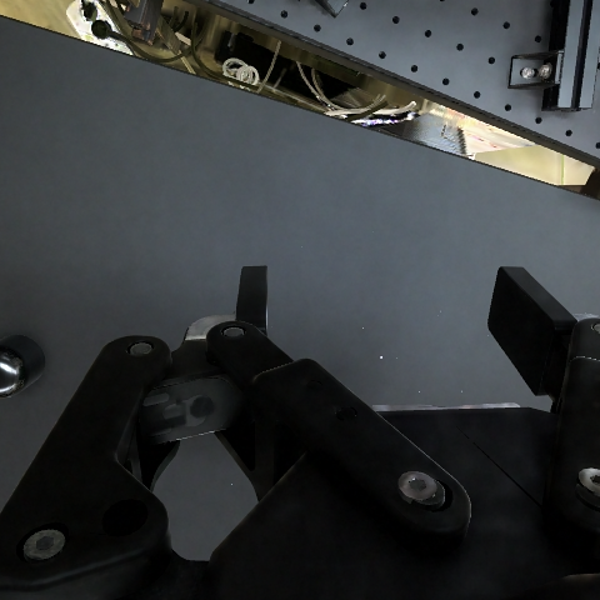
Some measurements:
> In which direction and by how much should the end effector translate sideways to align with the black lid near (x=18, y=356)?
Something like 27.0 cm left.
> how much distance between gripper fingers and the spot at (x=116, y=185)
41.0 cm away.
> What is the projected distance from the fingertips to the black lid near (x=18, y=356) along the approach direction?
Approximately 29.2 cm.
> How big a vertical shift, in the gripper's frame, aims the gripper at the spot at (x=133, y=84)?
Roughly 2.2 cm up.
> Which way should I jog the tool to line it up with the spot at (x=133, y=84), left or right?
Hmm, left.
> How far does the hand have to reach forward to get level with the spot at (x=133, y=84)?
Around 38.6 cm forward.
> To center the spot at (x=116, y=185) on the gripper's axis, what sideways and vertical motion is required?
It's 17.7 cm left and 6.5 cm down in the gripper's frame.
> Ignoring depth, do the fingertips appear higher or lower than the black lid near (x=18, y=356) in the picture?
The fingertips are higher in the picture.
